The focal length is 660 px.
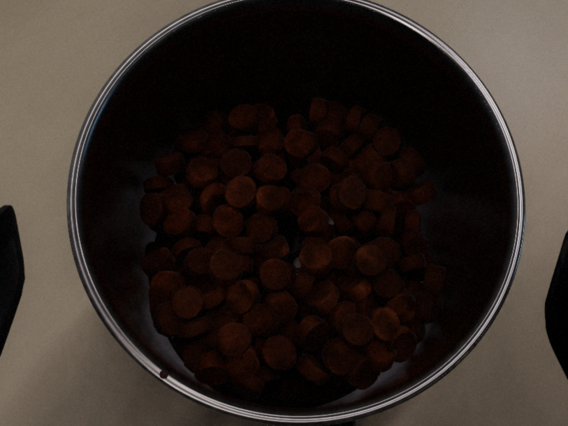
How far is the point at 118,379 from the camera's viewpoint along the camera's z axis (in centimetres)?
18.4

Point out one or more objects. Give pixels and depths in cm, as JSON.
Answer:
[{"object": "kibble pellet", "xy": [353, 197], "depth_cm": 15.1}, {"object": "kibble handful", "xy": [330, 156], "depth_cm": 15.7}]

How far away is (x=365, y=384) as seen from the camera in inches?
5.64

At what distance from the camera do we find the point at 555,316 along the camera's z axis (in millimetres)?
124

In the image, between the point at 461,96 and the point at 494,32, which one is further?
the point at 494,32

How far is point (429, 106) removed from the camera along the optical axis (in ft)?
0.47

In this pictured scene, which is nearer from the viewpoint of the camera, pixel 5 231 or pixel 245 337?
pixel 5 231

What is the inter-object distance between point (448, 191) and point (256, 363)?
2.34 inches

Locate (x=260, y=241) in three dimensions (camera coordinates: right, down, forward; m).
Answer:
(-0.005, 0.007, 0.154)

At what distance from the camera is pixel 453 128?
5.55 inches

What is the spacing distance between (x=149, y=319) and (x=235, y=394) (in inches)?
1.48

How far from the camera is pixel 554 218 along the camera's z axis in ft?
0.67

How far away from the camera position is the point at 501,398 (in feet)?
0.61

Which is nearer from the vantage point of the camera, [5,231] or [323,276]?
[5,231]

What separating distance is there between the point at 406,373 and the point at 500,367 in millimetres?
75

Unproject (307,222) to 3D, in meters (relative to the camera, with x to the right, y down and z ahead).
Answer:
(0.005, 0.002, 0.154)

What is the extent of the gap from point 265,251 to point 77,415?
2.97 inches

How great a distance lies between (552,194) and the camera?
0.21 meters
